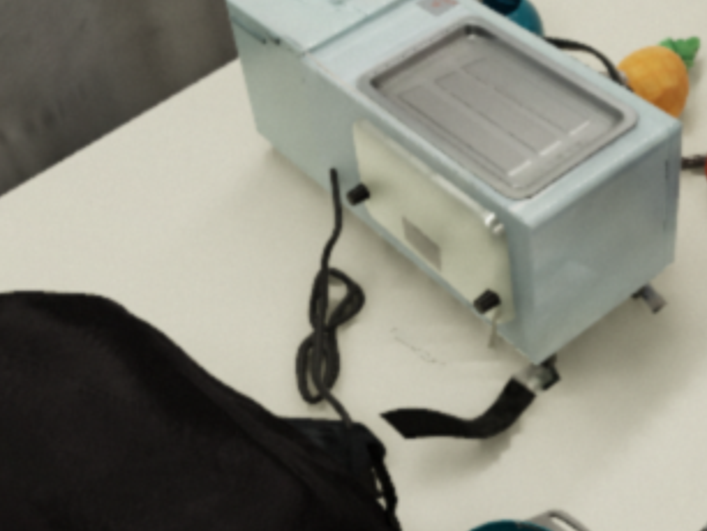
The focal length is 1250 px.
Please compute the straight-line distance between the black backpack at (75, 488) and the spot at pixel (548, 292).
~406mm.

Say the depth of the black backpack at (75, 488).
~908mm.

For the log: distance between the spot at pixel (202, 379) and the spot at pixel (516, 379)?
~293mm.

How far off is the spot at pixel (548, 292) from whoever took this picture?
~1043mm.

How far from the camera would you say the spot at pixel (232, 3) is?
~1235mm.

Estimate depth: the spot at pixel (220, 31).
~1990mm.

